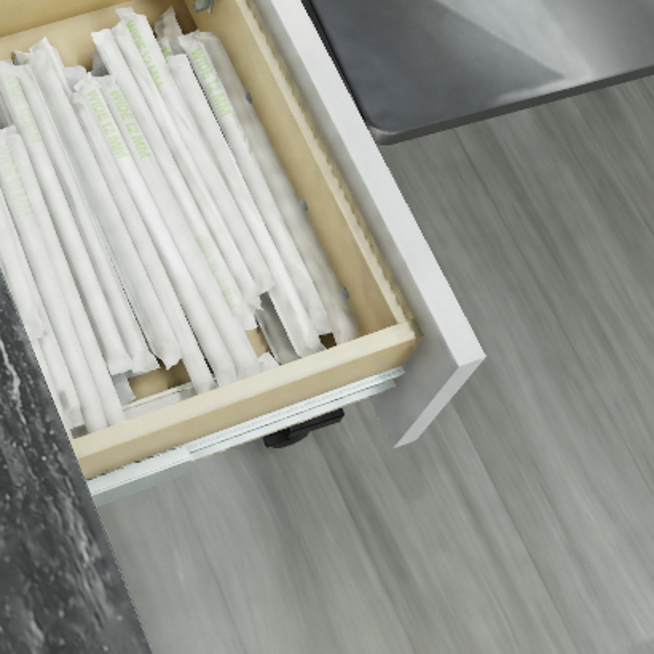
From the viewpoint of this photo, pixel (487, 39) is 99.1 cm away.
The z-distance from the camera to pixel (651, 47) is 101.7 cm.
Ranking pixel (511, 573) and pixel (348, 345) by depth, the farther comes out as pixel (511, 573).
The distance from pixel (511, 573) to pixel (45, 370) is 92.3 cm.
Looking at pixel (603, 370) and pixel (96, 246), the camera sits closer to pixel (96, 246).
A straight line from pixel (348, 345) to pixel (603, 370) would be 99.5 cm long.
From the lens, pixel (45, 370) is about 82.9 cm away.
